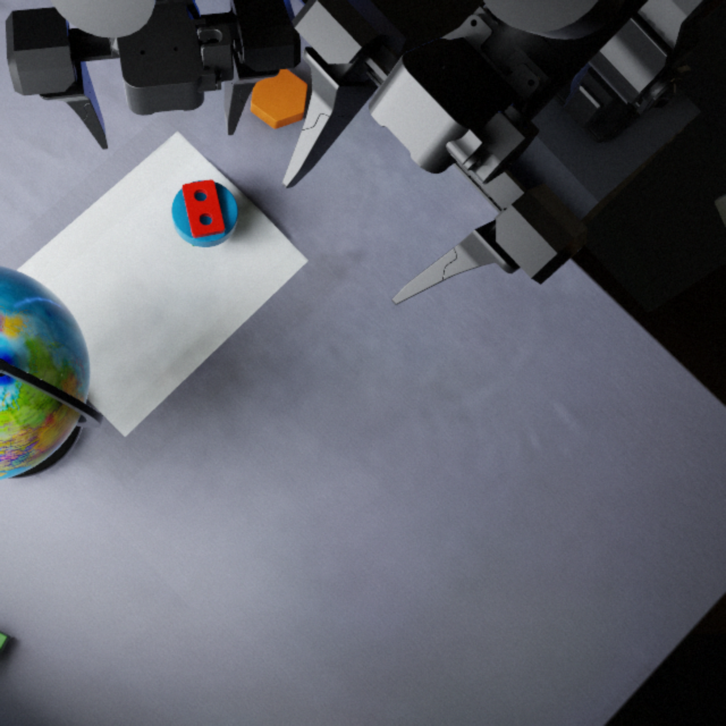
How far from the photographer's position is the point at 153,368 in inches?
32.22

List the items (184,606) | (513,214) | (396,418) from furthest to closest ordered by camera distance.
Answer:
(396,418) > (184,606) > (513,214)

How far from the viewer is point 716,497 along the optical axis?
0.864 m

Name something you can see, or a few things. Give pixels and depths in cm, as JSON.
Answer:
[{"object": "blue round block", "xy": [224, 196], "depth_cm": 81.6}, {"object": "red block", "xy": [200, 211], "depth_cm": 80.3}]

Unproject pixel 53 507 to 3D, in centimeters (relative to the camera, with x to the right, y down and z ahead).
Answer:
(-23.4, 11.0, 78.4)

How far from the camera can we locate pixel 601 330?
882 millimetres

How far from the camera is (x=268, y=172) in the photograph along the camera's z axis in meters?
0.870

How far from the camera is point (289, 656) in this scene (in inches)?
30.91

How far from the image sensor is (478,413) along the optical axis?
2.788 ft

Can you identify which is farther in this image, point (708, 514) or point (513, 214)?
point (708, 514)

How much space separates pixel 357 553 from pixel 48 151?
411mm

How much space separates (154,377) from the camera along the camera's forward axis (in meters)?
0.817

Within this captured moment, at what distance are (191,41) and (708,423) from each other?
0.530 m

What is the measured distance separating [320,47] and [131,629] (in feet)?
1.513

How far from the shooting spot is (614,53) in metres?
0.798

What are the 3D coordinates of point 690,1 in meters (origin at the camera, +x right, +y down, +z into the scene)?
(0.238, -0.263, 0.754)

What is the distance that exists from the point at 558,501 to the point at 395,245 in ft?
0.825

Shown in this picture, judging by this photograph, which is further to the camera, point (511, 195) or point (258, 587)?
point (258, 587)
